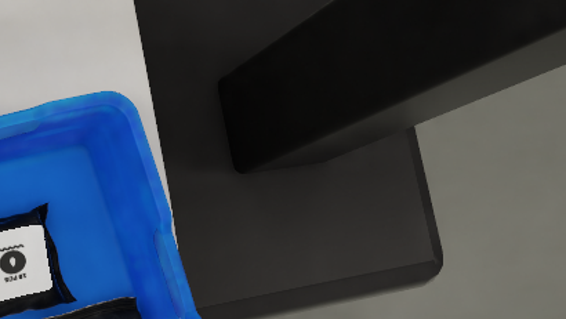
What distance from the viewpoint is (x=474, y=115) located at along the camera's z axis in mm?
2044

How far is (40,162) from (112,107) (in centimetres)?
9.3

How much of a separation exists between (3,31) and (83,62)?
76mm

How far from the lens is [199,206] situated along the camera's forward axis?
147.4 centimetres

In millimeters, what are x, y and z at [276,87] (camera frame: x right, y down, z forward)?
(-8, -95, 1355)

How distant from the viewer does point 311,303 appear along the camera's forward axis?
153.3 cm

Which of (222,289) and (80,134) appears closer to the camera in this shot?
(80,134)

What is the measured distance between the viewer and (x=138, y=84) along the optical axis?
0.93 meters

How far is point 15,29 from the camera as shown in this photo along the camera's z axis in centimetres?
89.2

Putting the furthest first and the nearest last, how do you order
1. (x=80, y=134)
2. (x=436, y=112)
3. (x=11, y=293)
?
(x=436, y=112)
(x=80, y=134)
(x=11, y=293)

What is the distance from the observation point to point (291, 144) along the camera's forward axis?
1.34 m

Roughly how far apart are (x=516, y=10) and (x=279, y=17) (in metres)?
0.70

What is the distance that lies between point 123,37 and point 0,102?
0.13m

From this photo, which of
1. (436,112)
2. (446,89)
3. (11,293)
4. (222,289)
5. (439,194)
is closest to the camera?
(11,293)

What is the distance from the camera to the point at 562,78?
85.03 inches

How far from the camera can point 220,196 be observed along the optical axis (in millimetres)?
1491

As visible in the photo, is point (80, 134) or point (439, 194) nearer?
point (80, 134)

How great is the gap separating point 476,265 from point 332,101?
33.39 inches

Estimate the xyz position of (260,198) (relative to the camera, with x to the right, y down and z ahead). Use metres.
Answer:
(-0.034, 0.057, 1.519)

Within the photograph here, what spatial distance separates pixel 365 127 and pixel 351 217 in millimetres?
334

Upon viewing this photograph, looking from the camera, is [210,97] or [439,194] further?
[439,194]

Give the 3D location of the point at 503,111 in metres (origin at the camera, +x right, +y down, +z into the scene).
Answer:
(0.435, -0.096, 2.077)

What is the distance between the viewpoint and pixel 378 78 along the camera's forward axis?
1139mm
